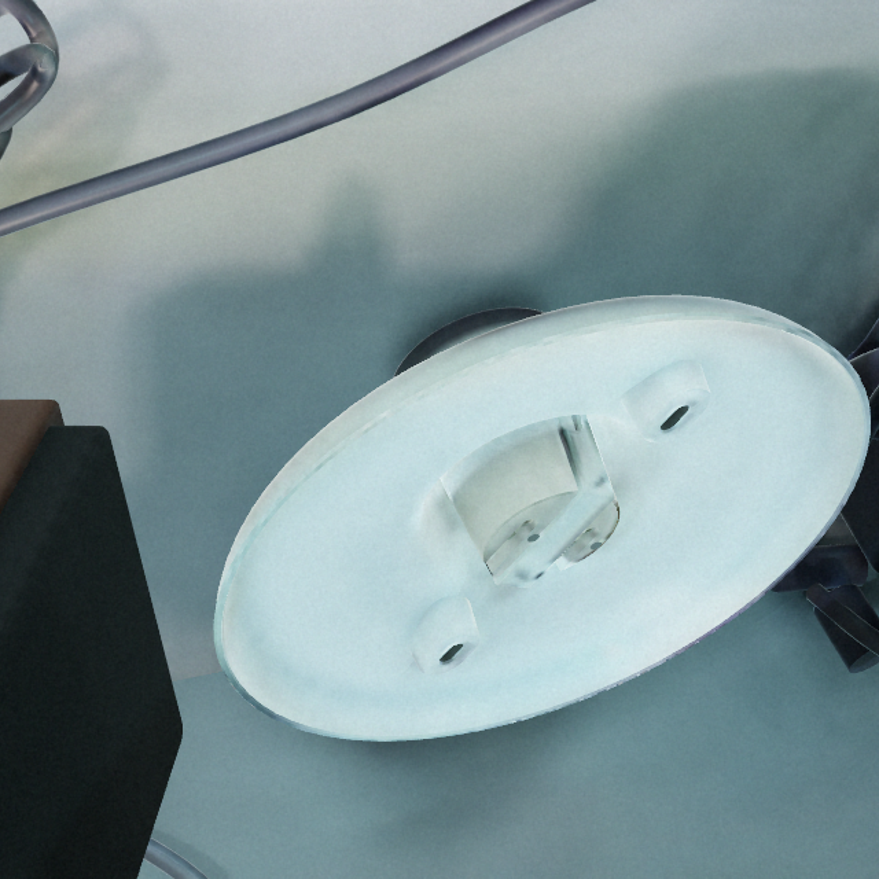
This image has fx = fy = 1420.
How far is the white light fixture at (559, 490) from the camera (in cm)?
29.1
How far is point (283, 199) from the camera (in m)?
0.266
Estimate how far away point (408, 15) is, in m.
0.244
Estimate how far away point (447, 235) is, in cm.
28.9
